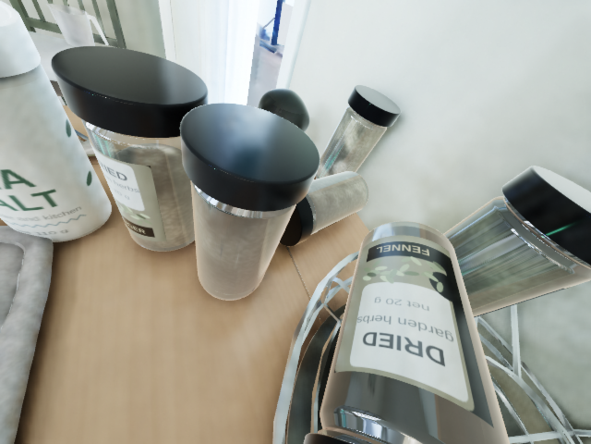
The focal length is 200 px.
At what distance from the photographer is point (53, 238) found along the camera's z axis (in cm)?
10.5

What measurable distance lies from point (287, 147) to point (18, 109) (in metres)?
0.092

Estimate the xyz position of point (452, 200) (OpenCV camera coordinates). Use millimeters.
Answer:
(114, -16, 148)

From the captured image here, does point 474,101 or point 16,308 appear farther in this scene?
point 474,101

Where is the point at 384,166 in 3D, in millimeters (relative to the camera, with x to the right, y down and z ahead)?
(84, -53, 192)

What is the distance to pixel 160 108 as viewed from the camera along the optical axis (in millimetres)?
63

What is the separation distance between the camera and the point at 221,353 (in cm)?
10.2

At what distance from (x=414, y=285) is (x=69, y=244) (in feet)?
0.546

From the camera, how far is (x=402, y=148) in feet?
0.575

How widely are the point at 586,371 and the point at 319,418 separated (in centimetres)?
14.2

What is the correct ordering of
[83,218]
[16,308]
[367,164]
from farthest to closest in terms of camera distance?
[367,164], [83,218], [16,308]

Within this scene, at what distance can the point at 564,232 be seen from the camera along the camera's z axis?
0.206 ft

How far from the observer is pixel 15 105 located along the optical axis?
0.222 ft

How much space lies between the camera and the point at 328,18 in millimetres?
229

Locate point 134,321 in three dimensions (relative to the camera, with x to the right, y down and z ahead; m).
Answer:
(-0.079, 0.048, 0.100)

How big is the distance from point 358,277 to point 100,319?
0.120 m

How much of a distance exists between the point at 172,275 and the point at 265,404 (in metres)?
0.082

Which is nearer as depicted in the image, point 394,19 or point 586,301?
point 586,301

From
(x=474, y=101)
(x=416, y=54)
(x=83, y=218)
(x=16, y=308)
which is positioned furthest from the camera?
(x=416, y=54)

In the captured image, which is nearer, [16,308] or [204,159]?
[204,159]

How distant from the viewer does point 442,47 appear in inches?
5.54

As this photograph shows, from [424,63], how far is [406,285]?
0.176m

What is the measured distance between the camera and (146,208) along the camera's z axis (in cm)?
9.1
